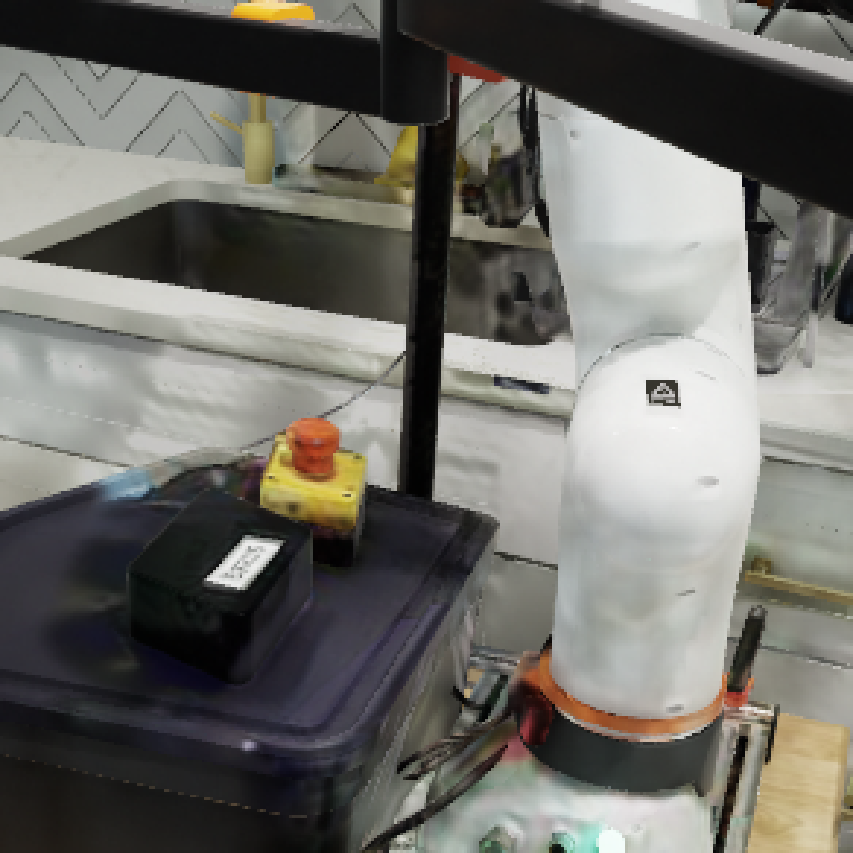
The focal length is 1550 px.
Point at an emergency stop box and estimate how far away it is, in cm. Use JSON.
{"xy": [328, 506], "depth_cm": 109.7}
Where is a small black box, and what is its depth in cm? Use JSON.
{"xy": [208, 579], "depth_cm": 98.0}
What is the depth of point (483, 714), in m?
1.264
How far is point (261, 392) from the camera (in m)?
1.707
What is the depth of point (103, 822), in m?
0.975
